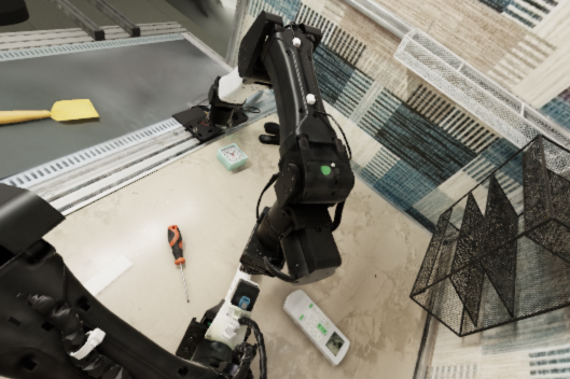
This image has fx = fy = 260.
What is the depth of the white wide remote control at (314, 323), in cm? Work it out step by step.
True size ≈ 14.7 cm
Edge pixels: (289, 295), (343, 356)
Apparent size = √((343 - 289)² + (356 - 295)²) = 81 px
Distance = focal length × true size / apparent size = 260 × 14.7 / 81 = 47.2 cm
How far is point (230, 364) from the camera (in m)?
0.260
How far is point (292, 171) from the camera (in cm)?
29.4
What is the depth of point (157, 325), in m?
0.431
